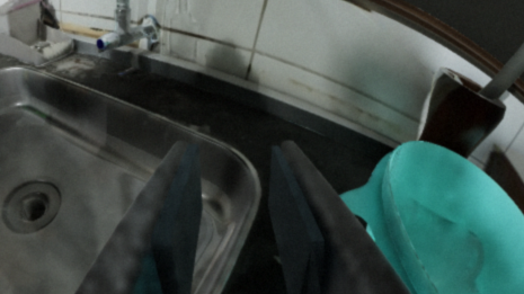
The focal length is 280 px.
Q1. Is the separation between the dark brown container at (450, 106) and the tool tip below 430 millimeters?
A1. yes

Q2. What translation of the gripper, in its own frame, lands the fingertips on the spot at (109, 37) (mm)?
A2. 171 to the left, 70 up, 310 forward

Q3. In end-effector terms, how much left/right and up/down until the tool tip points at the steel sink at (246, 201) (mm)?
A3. 16 to the right, 121 down

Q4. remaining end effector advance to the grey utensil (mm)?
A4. 139

